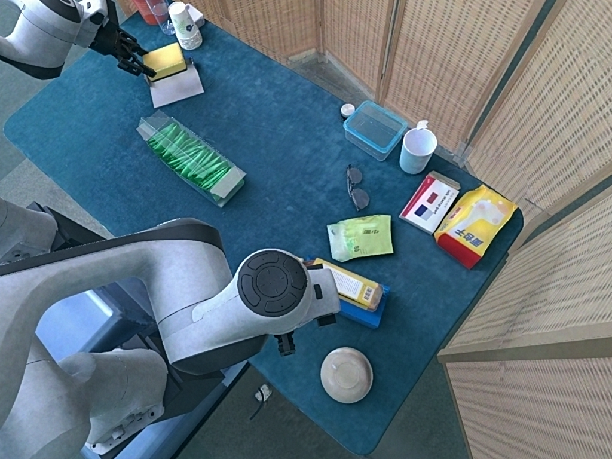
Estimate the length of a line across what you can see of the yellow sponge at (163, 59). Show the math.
Physical span ≈ 8.1 cm
Edge pixels: (159, 48), (169, 76)
Apparent span = √((169 − 159)² + (76 − 48)²) = 30 px
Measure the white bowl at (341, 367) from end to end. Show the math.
Physical span ≈ 10.9 cm
Edge pixels: (321, 375), (372, 375)
Apparent span = 372 − 321 = 51 px
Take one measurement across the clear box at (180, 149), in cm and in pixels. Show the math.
Physical span ≈ 28.9 cm
Edge pixels: (141, 118), (235, 193)
Apparent span = √((235 − 141)² + (193 − 118)²) = 120 px
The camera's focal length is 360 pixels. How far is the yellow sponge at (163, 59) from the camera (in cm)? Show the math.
Distance from the camera = focal length × physical span / apparent span = 360 × 8.1 / 30 = 97.2 cm
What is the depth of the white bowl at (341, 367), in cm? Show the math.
Distance from the camera = focal length × physical span / apparent span = 360 × 10.9 / 51 = 76.9 cm
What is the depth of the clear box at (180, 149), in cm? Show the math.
Distance from the camera = focal length × physical span / apparent span = 360 × 28.9 / 120 = 86.7 cm
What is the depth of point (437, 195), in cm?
91.6
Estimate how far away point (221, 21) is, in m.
1.592
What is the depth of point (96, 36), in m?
0.875
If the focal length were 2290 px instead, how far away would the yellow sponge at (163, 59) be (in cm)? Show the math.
Distance from the camera = focal length × physical span / apparent span = 2290 × 8.1 / 30 = 618.3 cm
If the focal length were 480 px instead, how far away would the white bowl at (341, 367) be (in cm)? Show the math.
Distance from the camera = focal length × physical span / apparent span = 480 × 10.9 / 51 = 102.6 cm
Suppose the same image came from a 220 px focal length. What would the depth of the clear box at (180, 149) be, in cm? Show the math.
Distance from the camera = focal length × physical span / apparent span = 220 × 28.9 / 120 = 53.0 cm
